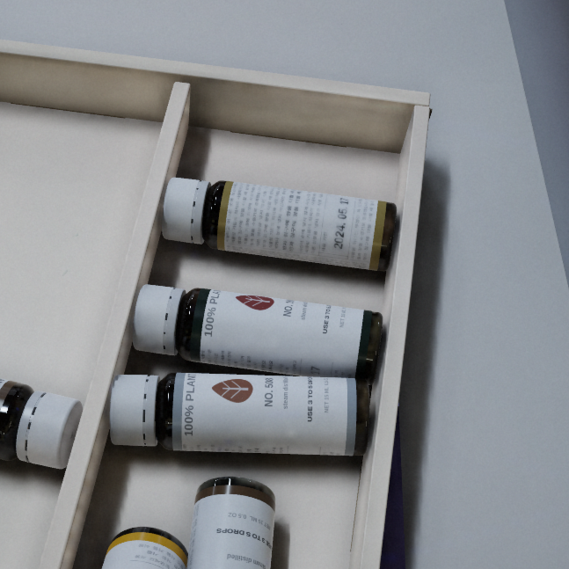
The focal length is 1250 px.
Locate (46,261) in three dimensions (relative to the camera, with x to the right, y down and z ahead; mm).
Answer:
(-82, -8, 432)

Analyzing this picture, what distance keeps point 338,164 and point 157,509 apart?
0.15 metres

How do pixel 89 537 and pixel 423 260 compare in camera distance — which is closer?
pixel 89 537

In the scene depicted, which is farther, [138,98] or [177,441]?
[138,98]

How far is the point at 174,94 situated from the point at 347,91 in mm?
62

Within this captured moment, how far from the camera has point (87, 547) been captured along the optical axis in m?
0.37

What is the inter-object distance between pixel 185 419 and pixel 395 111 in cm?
14.5

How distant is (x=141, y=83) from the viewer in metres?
0.46

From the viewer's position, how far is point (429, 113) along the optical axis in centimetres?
44.4

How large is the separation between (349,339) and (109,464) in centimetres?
8.4

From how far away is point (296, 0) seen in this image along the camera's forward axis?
1.703ft

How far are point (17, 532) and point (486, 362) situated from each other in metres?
0.16

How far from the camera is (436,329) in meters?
0.43

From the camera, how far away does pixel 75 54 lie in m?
0.46

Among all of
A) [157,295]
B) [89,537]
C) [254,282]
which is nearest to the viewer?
[89,537]

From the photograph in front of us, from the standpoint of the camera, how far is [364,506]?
363 millimetres

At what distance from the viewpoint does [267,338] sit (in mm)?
392

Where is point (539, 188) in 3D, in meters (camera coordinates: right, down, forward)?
(0.095, -0.036, 0.464)

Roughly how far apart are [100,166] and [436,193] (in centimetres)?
12.4

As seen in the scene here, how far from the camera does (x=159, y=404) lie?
37.7 cm

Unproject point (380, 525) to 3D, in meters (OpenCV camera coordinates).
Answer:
(0.027, 0.068, 0.353)

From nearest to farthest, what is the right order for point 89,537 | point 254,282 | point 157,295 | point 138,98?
point 89,537 < point 157,295 < point 254,282 < point 138,98
